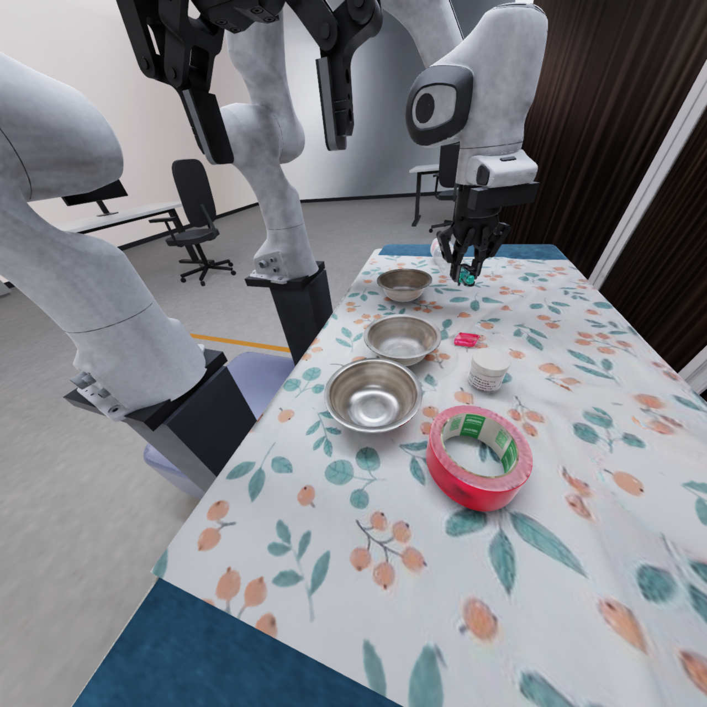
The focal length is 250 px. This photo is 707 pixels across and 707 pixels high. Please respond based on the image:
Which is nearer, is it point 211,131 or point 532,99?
point 211,131

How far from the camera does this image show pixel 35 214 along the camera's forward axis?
25.5cm

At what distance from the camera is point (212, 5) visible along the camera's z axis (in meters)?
0.130

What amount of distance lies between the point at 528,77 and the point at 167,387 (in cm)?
66.1

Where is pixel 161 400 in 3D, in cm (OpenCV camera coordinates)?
(-30.8, 7.5, 39.7)

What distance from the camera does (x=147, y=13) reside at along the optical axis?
0.143 metres

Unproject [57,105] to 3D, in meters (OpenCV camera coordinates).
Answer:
(-0.307, -0.256, 0.257)

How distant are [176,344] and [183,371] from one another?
4.5 cm

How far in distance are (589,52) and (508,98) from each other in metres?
0.876

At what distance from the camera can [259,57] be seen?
47.7 cm

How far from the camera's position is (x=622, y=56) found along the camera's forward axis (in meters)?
0.668

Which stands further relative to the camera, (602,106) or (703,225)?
(602,106)

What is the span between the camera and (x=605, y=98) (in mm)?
720

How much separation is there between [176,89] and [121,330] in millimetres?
302

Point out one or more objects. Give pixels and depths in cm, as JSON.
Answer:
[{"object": "steel bowl", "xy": [407, 337], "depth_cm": 49.5}, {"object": "white lidded jar", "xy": [479, 380], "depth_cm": 37.1}, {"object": "red tape roll", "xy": [487, 494], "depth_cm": 23.7}]

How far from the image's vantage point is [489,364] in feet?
1.165

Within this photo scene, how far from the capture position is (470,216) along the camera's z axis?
1.393 ft
